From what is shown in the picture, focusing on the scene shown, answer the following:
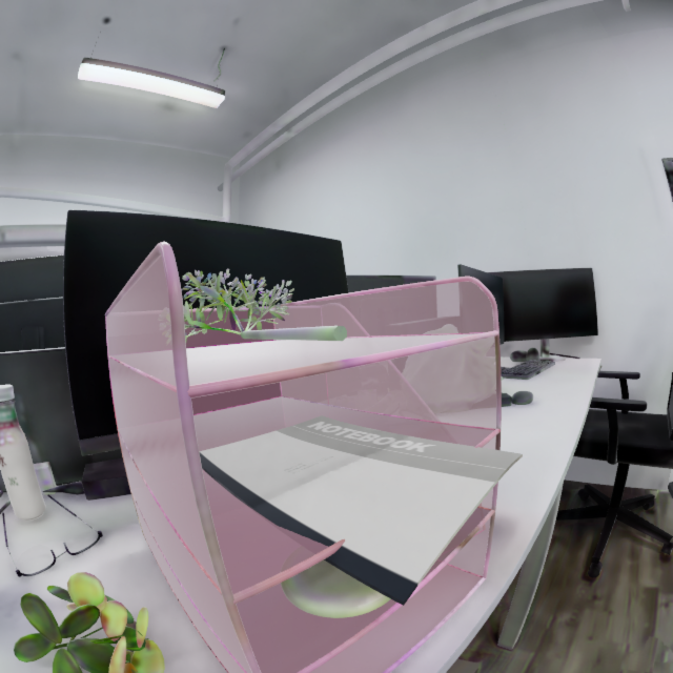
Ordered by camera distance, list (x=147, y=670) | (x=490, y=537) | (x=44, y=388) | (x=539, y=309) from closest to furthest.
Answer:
(x=147, y=670) < (x=490, y=537) < (x=44, y=388) < (x=539, y=309)

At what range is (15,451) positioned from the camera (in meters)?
0.295

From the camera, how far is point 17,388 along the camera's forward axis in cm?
38.1

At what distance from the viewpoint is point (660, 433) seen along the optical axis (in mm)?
851

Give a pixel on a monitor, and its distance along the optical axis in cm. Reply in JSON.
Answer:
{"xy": [544, 319], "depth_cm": 153.5}

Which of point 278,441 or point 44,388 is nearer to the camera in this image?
point 278,441

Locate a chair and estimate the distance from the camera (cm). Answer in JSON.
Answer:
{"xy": [653, 436], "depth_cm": 84.9}

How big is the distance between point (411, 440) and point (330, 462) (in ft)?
0.225

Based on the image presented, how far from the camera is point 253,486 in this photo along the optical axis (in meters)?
0.186

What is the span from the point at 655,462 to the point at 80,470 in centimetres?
159.0

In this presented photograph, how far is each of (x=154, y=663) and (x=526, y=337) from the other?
1825 mm

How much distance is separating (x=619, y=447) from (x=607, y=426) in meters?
0.234

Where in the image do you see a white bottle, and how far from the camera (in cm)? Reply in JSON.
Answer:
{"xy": [28, 487], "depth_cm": 30.3}

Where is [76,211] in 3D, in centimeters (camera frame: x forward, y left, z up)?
(34.6, 35.4, 17.0)

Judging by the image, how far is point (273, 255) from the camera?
58.8 centimetres

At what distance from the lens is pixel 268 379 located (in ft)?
0.352

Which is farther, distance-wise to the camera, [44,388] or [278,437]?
[44,388]

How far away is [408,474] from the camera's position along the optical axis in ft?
0.586

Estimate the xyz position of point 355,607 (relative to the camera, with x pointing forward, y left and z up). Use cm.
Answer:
(15.0, -1.1, -15.4)

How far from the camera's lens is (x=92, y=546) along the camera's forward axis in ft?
0.929
